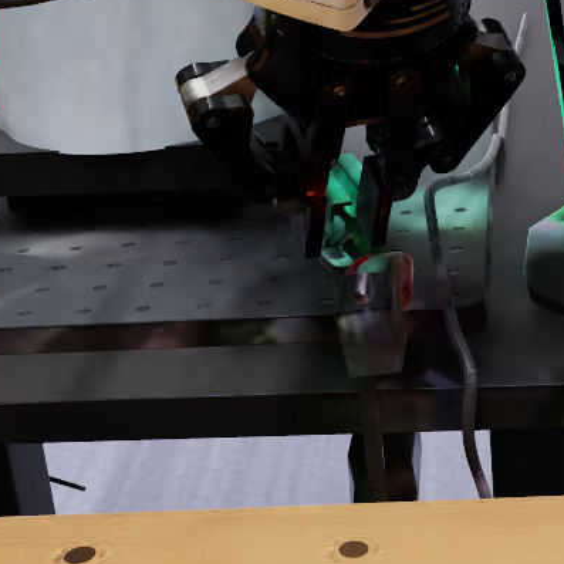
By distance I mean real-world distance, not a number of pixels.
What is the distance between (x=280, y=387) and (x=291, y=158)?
0.302 ft

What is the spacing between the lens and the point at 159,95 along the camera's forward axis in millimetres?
666

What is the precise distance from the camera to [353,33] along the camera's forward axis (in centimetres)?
48.4

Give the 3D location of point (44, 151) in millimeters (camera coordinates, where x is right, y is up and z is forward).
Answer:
(-111, 61, 681)

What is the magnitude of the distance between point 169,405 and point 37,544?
0.132 meters

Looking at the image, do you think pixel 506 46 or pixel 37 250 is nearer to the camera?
pixel 506 46

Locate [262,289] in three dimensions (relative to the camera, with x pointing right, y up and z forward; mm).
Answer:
(-8, -3, 614)

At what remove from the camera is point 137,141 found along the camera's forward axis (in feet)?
2.190

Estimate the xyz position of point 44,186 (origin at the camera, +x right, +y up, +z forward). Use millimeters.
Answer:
(-112, 45, 688)

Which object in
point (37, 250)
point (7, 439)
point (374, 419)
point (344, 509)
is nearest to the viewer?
point (344, 509)

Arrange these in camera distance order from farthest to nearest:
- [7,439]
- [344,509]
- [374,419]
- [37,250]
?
[37,250], [7,439], [374,419], [344,509]

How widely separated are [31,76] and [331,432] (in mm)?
244

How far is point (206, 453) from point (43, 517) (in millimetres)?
1841

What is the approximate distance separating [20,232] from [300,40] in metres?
0.263

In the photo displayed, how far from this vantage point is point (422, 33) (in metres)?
0.491

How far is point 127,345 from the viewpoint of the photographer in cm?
60.1

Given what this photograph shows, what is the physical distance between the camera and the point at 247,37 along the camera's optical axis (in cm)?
52.8

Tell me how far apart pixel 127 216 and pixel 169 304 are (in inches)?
4.83

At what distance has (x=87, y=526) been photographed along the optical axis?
440mm

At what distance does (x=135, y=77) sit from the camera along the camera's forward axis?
26.10 inches

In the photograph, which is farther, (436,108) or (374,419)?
(436,108)

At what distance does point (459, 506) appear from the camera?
42.8 centimetres

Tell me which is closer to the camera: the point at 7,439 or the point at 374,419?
the point at 374,419
